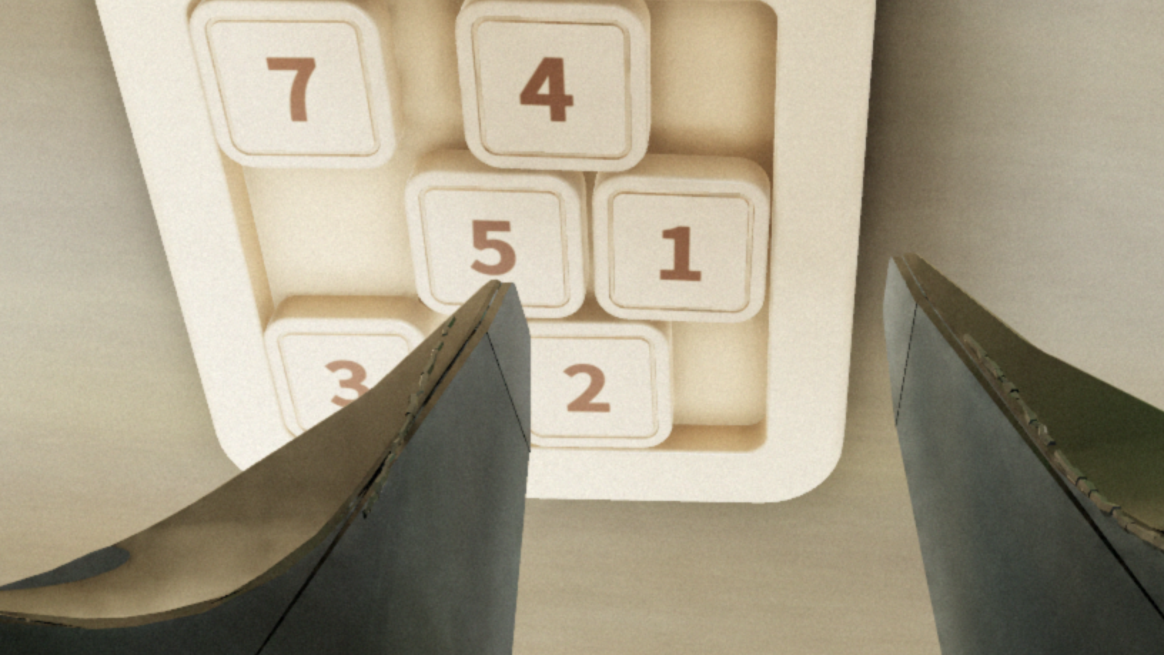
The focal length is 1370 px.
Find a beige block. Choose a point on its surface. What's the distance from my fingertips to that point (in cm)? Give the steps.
Where the fingertips would meet: at (696, 254), depth ≈ 14.5 cm
Beige block: at (521, 63), depth ≈ 20.2 cm
Ahead = object depth - fingertip depth = 20.2 - 14.5 = 5.7 cm
Right of the fingertips ≈ -2.7 cm
Down from the fingertips ≈ -3.0 cm
Straight-line distance = sqrt(ahead^2 + right^2 + down^2) = sqrt(5.7^2 + (-2.7)^2 + (-3.0)^2) = 7.0 cm
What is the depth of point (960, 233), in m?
0.23
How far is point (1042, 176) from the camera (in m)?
0.23
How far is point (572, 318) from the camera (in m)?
0.23
